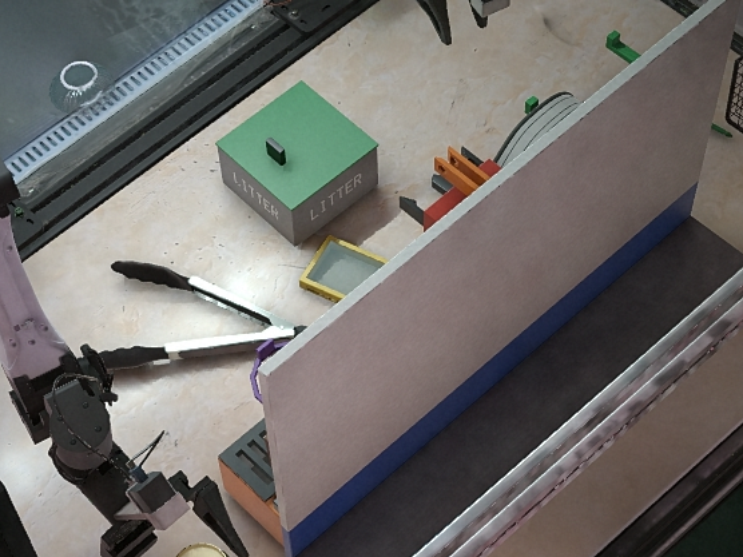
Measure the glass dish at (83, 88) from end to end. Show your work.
Physical size ≈ 8.0 cm
Endpoints: (49, 88), (114, 88)
Apparent size = 114 − 49 = 65 px
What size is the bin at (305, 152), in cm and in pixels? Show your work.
Physical size ≈ 15.5 cm
Endpoints: (245, 202), (351, 121)
Apparent size = √((351 − 245)² + (202 − 121)²) = 133 px
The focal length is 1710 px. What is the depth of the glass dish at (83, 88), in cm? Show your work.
Depth = focal length × physical size / apparent size = 1710 × 8.0 / 65 = 210.5 cm
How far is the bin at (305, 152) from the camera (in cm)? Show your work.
Depth = focal length × physical size / apparent size = 1710 × 15.5 / 133 = 199.3 cm
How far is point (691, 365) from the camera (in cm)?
137.2
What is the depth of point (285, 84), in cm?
207.8
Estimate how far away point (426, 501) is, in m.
1.737
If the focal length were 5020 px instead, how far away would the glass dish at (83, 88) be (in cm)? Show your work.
Depth = focal length × physical size / apparent size = 5020 × 8.0 / 65 = 617.8 cm
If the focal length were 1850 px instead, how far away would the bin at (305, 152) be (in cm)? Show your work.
Depth = focal length × physical size / apparent size = 1850 × 15.5 / 133 = 215.6 cm
